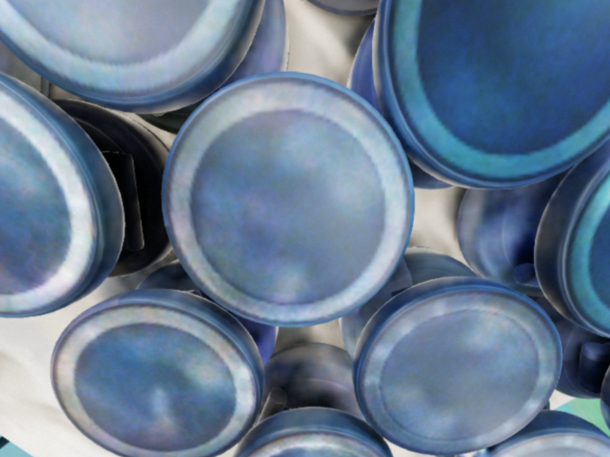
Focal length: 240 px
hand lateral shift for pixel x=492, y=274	right by 6.8 cm
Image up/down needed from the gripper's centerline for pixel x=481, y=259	up
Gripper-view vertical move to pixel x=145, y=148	up
